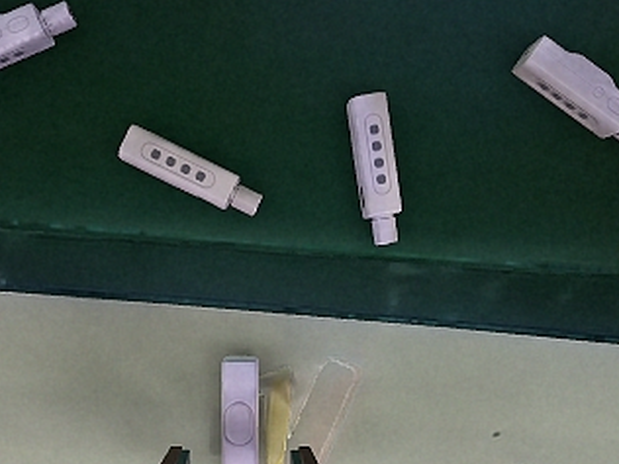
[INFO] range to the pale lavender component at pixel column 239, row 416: 19.5 cm
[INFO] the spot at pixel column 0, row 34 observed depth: 19.8 cm
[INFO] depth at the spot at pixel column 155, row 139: 20.4 cm
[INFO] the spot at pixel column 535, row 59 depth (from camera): 22.1 cm
